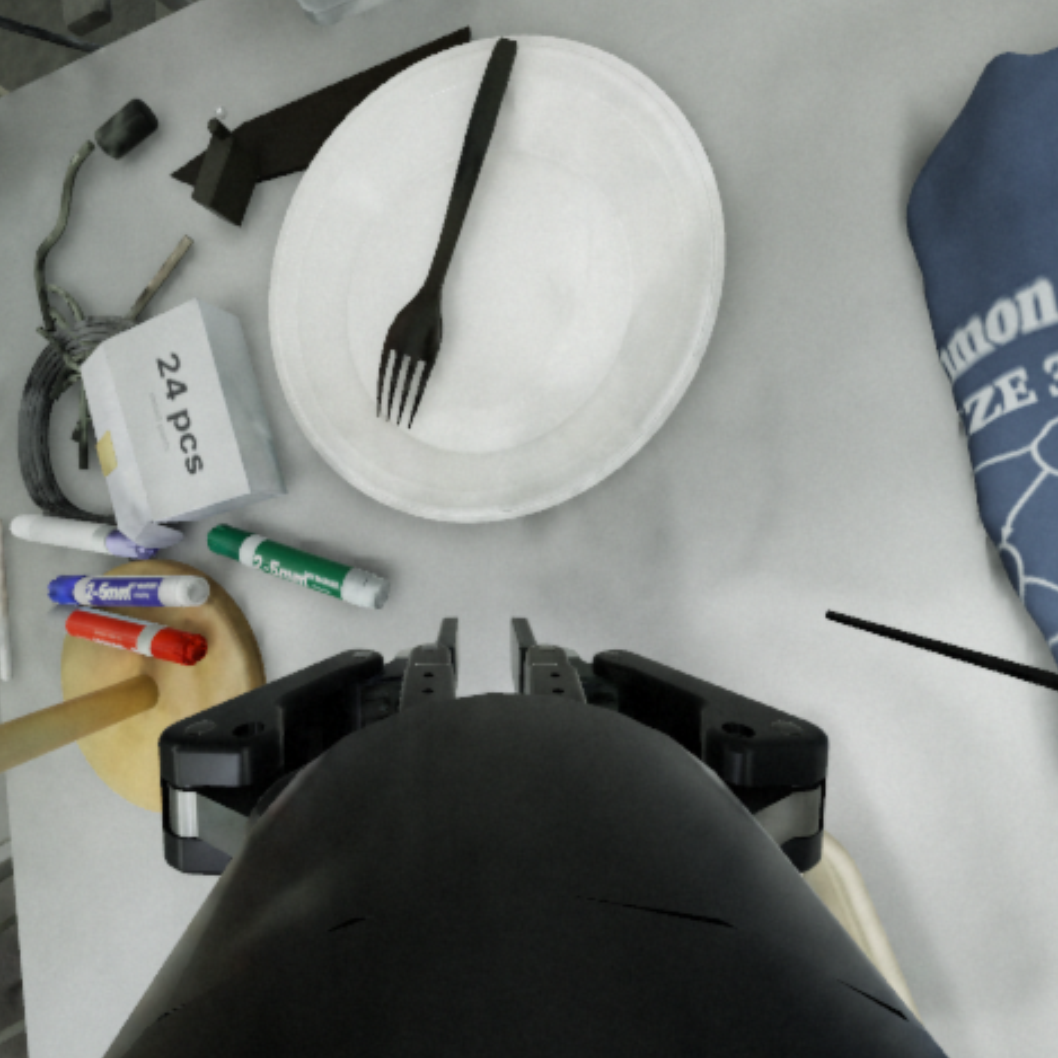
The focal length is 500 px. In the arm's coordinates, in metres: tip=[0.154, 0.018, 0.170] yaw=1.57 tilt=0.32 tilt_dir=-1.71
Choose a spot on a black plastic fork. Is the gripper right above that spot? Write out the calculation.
Black plastic fork: pixel (411, 334)
Spot straight below the gripper: (527, 605)
Error right in the picture: about -0.056 m
Error up in the picture: about 0.140 m
Picture right, in the arm's axes = (cos(yaw), sin(yaw)) = (cos(1.57), sin(1.57)) = (0.001, 1.000)
Picture up, in the arm's axes = (-sin(yaw), cos(yaw)) = (-1.000, 0.001)
Move = error right * picture right + error up * picture up = -0.056 * (0.001, 1.000) + 0.140 * (-1.000, 0.001) = (-0.140, -0.056) m
Target = tip + move = (0.154, 0.018) + (-0.140, -0.056) = (0.014, -0.038) m
Length of the move = sqrt((-0.140)^2 + (-0.056)^2) = 0.151 m
Lined up (within 0.02 m)? 0.151 >= 0.02, so no
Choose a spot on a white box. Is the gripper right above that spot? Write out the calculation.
White box: pixel (224, 456)
Spot straight below the gripper: (527, 605)
Error right in the picture: about -0.166 m
Error up in the picture: about 0.080 m
Picture right, in the arm's axes = (cos(yaw), sin(yaw)) = (cos(1.57), sin(1.57)) = (0.001, 1.000)
Picture up, in the arm's axes = (-sin(yaw), cos(yaw)) = (-1.000, 0.001)
Move = error right * picture right + error up * picture up = -0.166 * (0.001, 1.000) + 0.080 * (-1.000, 0.001) = (-0.080, -0.166) m
Target = tip + move = (0.154, 0.018) + (-0.080, -0.166) = (0.074, -0.148) m
Length of the move = sqrt((-0.080)^2 + (-0.166)^2) = 0.184 m
Lined up (within 0.02 m)? 0.184 >= 0.02, so no
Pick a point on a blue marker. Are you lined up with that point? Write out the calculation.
Blue marker: pixel (174, 594)
Spot straight below the gripper: (527, 605)
Error right in the picture: about -0.202 m
Error up in the picture: about 0.001 m
Picture right, in the arm's axes = (cos(yaw), sin(yaw)) = (cos(1.57), sin(1.57)) = (0.001, 1.000)
Picture up, in the arm's axes = (-sin(yaw), cos(yaw)) = (-1.000, 0.001)
Move = error right * picture right + error up * picture up = -0.202 * (0.001, 1.000) + 0.001 * (-1.000, 0.001) = (-0.001, -0.202) m
Target = tip + move = (0.154, 0.018) + (-0.001, -0.202) = (0.153, -0.184) m
Length of the move = sqrt((-0.001)^2 + (-0.202)^2) = 0.202 m
Lined up (within 0.02 m)? 0.202 >= 0.02, so no
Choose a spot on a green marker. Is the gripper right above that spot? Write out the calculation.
Green marker: pixel (314, 567)
Spot straight below the gripper: (527, 605)
Error right in the picture: about -0.118 m
Error up in the picture: about 0.018 m
Picture right, in the arm's axes = (cos(yaw), sin(yaw)) = (cos(1.57), sin(1.57)) = (0.001, 1.000)
Picture up, in the arm's axes = (-sin(yaw), cos(yaw)) = (-1.000, 0.001)
Move = error right * picture right + error up * picture up = -0.118 * (0.001, 1.000) + 0.018 * (-1.000, 0.001) = (-0.018, -0.118) m
Target = tip + move = (0.154, 0.018) + (-0.018, -0.118) = (0.136, -0.100) m
Length of the move = sqrt((-0.018)^2 + (-0.118)^2) = 0.119 m
Lined up (within 0.02 m)? 0.119 >= 0.02, so no
